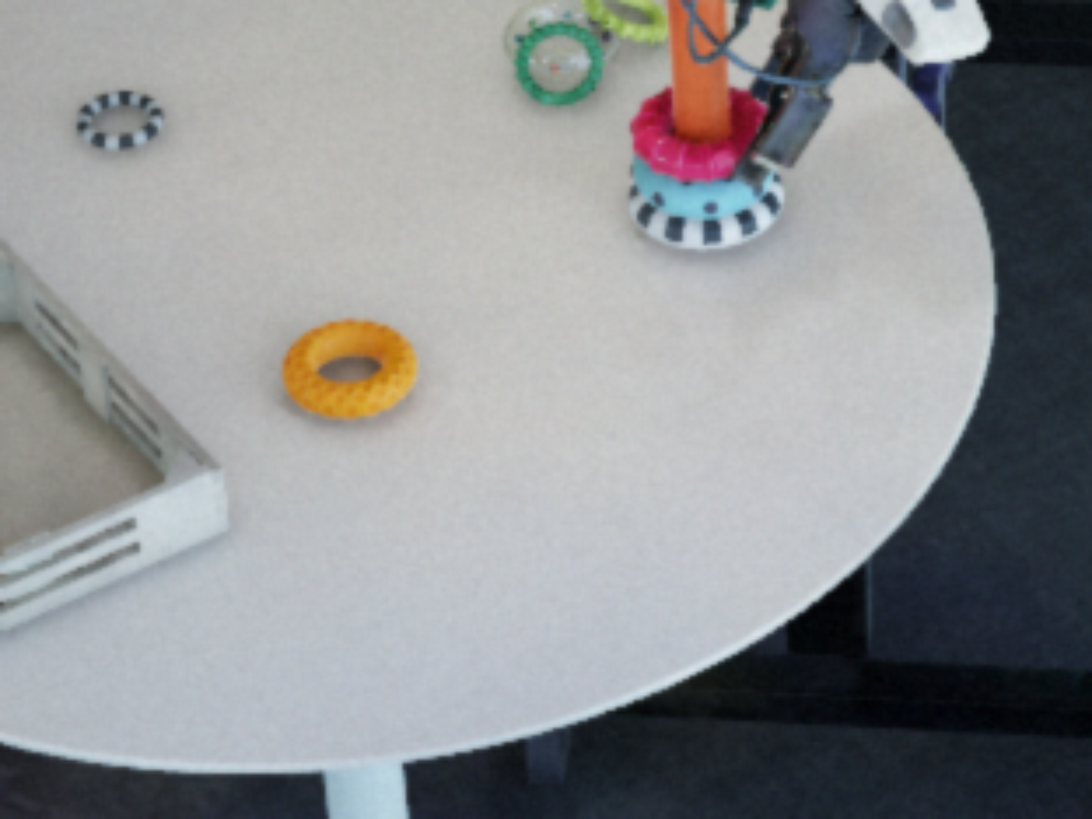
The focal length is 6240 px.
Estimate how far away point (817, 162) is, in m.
4.308
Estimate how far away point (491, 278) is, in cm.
421.7
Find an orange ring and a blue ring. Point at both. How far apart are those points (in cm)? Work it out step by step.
Orange ring: at (334, 393), depth: about 409.0 cm
Blue ring: at (684, 204), depth: about 420.4 cm
Difference in the image plane: about 25.8 cm
Depth difference = 420.4 - 409.0 = 11.4 cm
Total distance = sqrt(difference in the image plane^2 + depth difference^2) = sqrt(25.8^2 + 11.4^2) = 28.2 cm
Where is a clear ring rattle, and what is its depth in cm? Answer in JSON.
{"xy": [551, 12], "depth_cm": 442.0}
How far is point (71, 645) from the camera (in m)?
3.938
